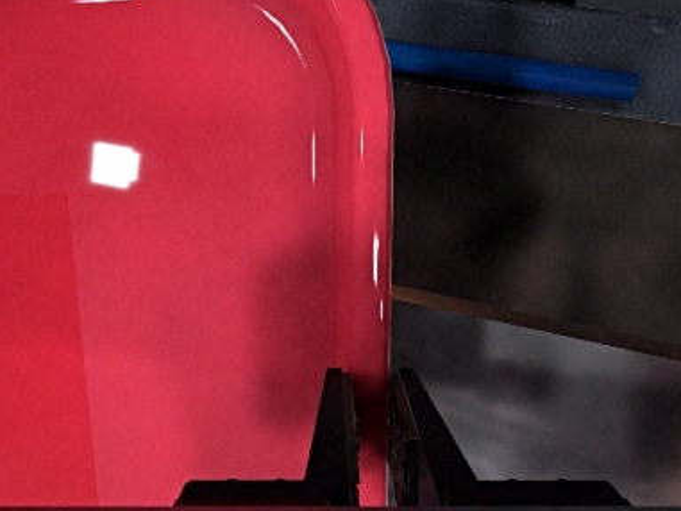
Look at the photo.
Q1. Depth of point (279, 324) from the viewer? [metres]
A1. 0.214 m

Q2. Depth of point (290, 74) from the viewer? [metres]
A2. 0.202 m

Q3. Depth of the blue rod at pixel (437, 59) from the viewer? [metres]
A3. 0.378 m

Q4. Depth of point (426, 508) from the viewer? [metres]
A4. 0.100 m

